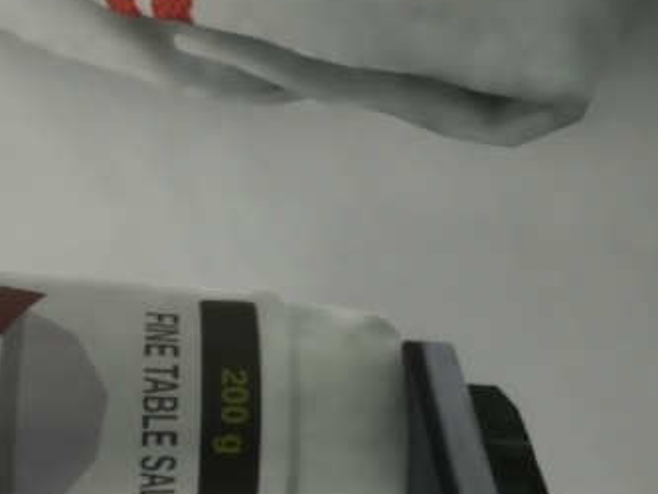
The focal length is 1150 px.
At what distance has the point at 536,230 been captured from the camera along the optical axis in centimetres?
26.5

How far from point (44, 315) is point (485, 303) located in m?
0.150

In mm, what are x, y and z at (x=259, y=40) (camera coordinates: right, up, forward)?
(-12, 35, 192)

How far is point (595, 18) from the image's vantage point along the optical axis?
0.166 meters

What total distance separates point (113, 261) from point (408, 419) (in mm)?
141

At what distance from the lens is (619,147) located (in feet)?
0.835

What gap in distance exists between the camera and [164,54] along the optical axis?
0.700 feet

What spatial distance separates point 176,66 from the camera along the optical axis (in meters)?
0.214

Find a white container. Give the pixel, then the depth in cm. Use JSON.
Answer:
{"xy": [200, 396], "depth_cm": 14.2}

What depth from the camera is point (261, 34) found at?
182 millimetres

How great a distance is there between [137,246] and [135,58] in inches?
2.77

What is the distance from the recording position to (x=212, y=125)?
0.258 m

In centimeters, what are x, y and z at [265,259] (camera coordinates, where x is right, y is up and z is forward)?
(-1.5, -0.3, 27.3)

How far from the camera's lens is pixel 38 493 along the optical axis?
0.138m

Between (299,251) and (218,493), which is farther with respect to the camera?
(299,251)

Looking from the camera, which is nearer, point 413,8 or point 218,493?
point 218,493

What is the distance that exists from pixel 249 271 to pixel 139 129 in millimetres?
44
